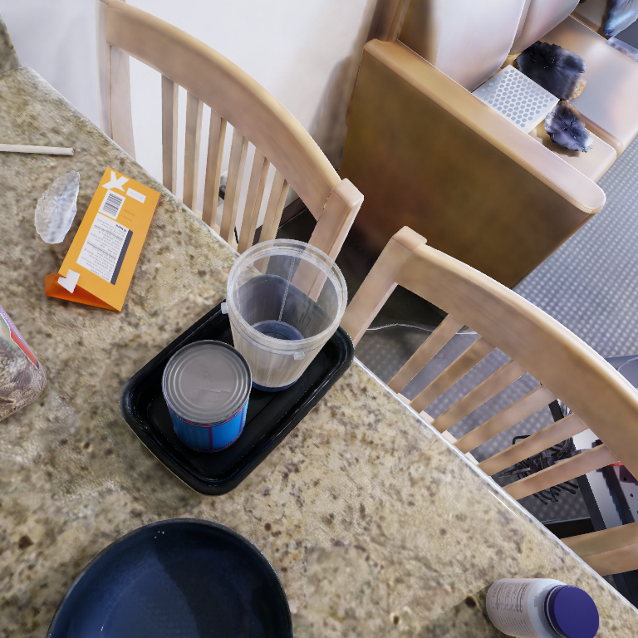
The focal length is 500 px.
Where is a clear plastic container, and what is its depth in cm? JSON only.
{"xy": [297, 283], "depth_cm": 48.7}
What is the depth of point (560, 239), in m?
1.275
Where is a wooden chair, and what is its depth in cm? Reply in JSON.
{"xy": [578, 366], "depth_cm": 55.0}
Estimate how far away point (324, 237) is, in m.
0.646
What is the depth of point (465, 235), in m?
1.466
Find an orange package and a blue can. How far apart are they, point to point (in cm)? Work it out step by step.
Orange package: at (107, 247), depth ≈ 55.0 cm
Blue can: at (205, 366), depth ≈ 42.3 cm
Difference in the image plane ≈ 18.0 cm
Depth difference = 55.0 − 42.3 = 12.7 cm
Straight-line distance = √(difference in the image plane² + depth difference²) = √(18.0² + 12.7²) = 22.0 cm
